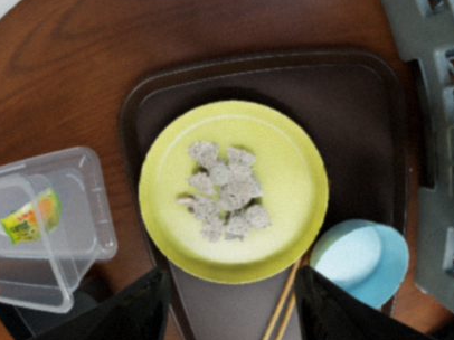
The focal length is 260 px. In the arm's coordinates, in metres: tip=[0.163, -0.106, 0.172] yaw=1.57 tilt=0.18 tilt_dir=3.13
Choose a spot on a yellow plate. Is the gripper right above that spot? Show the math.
Yellow plate: pixel (276, 244)
Spot straight below the gripper: (234, 187)
Error right in the image ≈ 0.047 m
Error up in the image ≈ -0.066 m
Image right, in the arm's axes = (cos(yaw), sin(yaw)) = (cos(1.57), sin(1.57)) = (0.001, 1.000)
Image up, in the arm's axes = (-sin(yaw), cos(yaw)) = (-1.000, 0.001)
Move = error right · image right + error up · image up = 0.047 · (0.001, 1.000) + (-0.066) · (-1.000, 0.001) = (0.066, 0.047) m
Target = tip + move = (0.163, -0.106) + (0.066, 0.047) = (0.229, -0.059) m
Distance to move = √(0.066² + 0.047²) = 0.081 m
Lined up (within 0.02 m)? 0.081 ≥ 0.02, so no
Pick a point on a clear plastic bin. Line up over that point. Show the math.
Clear plastic bin: pixel (74, 245)
Spot straight below the gripper: (234, 187)
Error right in the image ≈ -0.158 m
Error up in the image ≈ -0.048 m
Image right, in the arm's axes = (cos(yaw), sin(yaw)) = (cos(1.57), sin(1.57)) = (0.001, 1.000)
Image up, in the arm's axes = (-sin(yaw), cos(yaw)) = (-1.000, 0.001)
Move = error right · image right + error up · image up = -0.158 · (0.001, 1.000) + (-0.048) · (-1.000, 0.001) = (0.048, -0.158) m
Target = tip + move = (0.163, -0.106) + (0.048, -0.158) = (0.211, -0.264) m
Distance to move = √(0.048² + (-0.158)²) = 0.165 m
Lined up to begin with (within 0.02 m)? 0.165 ≥ 0.02, so no
